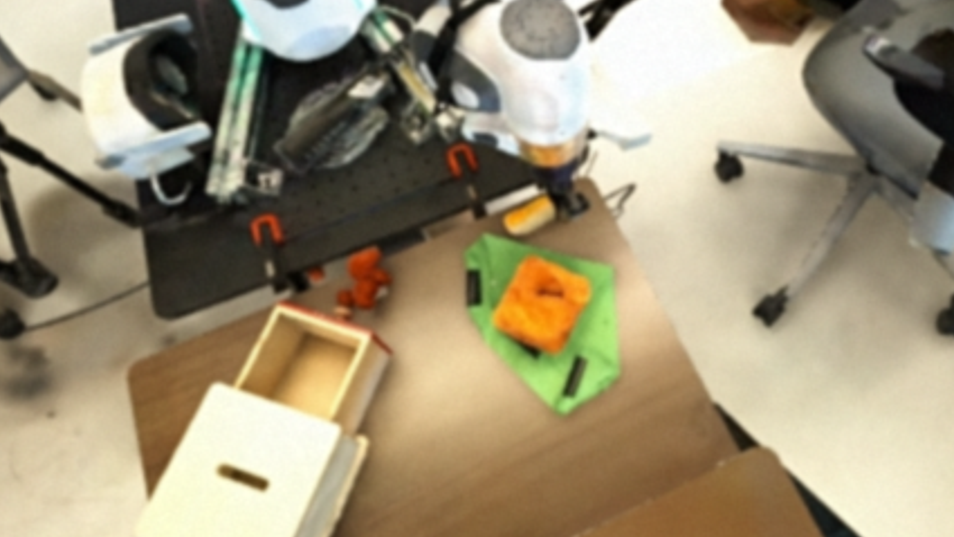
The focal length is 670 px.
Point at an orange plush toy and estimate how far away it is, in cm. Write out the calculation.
Location: (539, 288)
Edges: (523, 343), (561, 267)
Apparent size = √((561 - 523)² + (343 - 267)²) = 85 px
Actual size ≈ 10.2 cm
Distance from the camera = focal length · actual size / apparent size = 670 · 10.2 / 85 = 80.4 cm
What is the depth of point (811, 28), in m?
1.932
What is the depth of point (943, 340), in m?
1.524
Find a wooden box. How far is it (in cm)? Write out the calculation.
Location: (286, 441)
Edges: (202, 405), (358, 471)
Apparent size = √((358 - 202)² + (471 - 405)²) = 169 px
Actual size ≈ 18.0 cm
Distance from the camera = focal length · actual size / apparent size = 670 · 18.0 / 169 = 71.4 cm
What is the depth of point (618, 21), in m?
1.959
